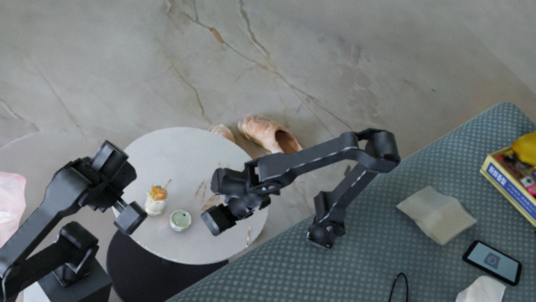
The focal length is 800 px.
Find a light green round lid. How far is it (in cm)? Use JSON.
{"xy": [180, 220], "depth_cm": 193.6}
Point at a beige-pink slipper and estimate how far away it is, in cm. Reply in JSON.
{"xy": [255, 130], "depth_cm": 266.6}
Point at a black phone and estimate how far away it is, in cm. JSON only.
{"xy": [492, 260], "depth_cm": 210.7}
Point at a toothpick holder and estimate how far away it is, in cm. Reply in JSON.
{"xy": [158, 208], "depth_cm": 191.9}
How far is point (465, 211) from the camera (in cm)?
213.2
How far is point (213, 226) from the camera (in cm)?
181.3
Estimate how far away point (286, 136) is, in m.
2.710
